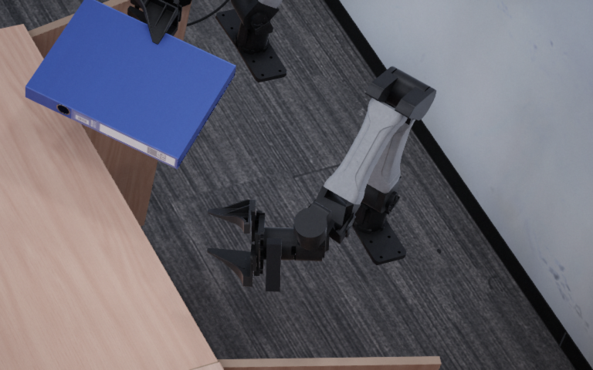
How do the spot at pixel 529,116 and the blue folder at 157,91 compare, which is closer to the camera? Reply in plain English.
The blue folder at 157,91 is the nearer one.

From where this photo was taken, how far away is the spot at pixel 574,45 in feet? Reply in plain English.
About 16.1 ft from the camera.

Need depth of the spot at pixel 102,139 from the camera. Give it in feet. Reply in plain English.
About 15.8 ft.

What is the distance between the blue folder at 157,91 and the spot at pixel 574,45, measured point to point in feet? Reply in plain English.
Just about 4.1 ft.

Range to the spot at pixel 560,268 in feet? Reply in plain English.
Estimated at 17.0 ft.

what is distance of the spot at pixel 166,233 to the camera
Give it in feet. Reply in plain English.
I'd say 17.2 ft.

